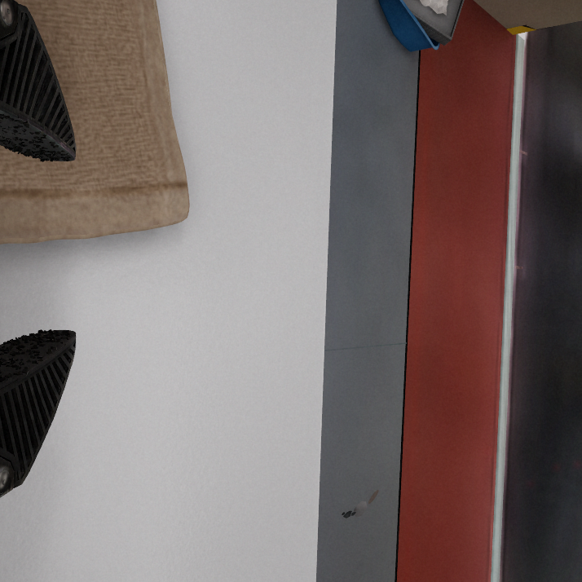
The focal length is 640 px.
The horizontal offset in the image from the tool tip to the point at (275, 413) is 1.7 inches right.
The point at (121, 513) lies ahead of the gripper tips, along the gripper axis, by 2.7 inches.
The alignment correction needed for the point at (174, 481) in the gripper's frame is 0.1 inches right and 4.3 inches down.
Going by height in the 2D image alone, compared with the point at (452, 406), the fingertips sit higher.
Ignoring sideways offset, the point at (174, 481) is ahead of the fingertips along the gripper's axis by 3.6 inches.
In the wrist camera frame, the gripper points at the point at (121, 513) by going down.
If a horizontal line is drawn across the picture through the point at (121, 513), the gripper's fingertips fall above it.
